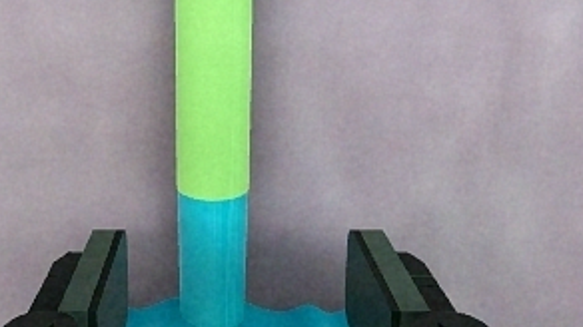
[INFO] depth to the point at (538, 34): 193 millimetres.
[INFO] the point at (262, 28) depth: 184 millimetres.
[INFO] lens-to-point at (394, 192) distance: 203 millimetres.
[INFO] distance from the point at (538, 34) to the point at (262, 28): 72 millimetres.
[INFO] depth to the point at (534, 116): 200 millimetres.
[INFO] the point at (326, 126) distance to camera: 195 millimetres.
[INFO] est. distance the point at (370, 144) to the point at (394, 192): 16 millimetres.
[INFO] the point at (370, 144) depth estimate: 198 millimetres.
